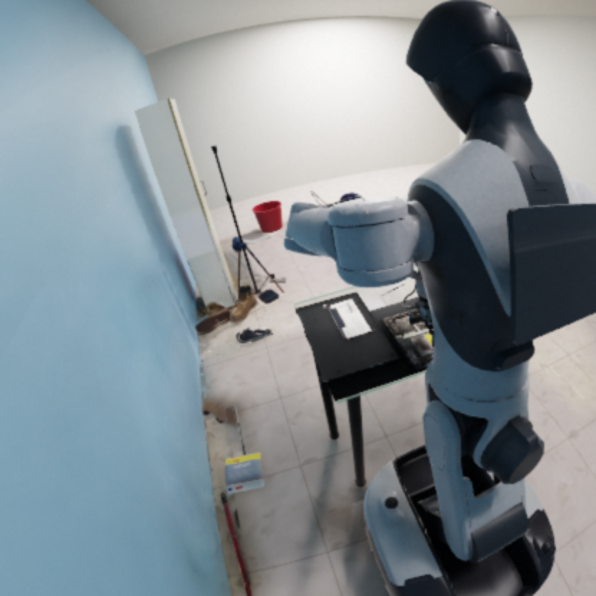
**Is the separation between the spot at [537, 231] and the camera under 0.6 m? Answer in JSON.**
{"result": true}

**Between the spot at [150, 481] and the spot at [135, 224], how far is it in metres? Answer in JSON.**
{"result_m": 1.35}

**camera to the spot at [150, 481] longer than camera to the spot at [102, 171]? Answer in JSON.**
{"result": false}

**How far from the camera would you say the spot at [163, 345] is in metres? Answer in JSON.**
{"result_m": 1.58}

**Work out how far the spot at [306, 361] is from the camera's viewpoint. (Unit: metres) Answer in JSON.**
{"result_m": 2.06}

